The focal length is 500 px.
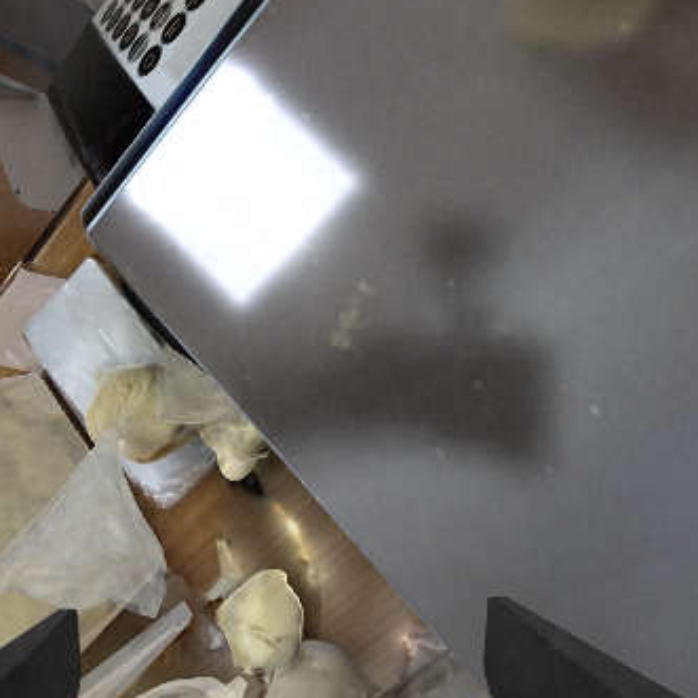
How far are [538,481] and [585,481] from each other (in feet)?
0.036

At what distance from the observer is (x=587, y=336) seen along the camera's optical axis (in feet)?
0.474

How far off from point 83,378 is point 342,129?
1.103ft

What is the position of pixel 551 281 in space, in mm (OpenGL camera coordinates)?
(50, 20, -143)

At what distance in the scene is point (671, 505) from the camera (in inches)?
5.86

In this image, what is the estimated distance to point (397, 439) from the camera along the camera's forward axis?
0.514 feet

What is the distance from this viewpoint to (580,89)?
5.30 inches

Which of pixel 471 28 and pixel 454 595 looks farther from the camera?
pixel 454 595

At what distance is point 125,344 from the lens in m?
0.372

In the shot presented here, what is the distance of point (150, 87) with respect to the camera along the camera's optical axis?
0.188 m

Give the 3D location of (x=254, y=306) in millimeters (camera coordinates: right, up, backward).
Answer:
(-33, 16, -157)

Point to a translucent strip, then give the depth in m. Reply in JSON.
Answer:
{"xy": [146, 648], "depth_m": 0.330}

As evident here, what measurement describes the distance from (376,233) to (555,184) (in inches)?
1.88

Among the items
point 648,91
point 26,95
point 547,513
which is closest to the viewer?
point 648,91

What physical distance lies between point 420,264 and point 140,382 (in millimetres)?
258

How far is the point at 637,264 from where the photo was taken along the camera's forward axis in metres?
0.140

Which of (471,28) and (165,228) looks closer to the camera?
(471,28)

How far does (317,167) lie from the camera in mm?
147
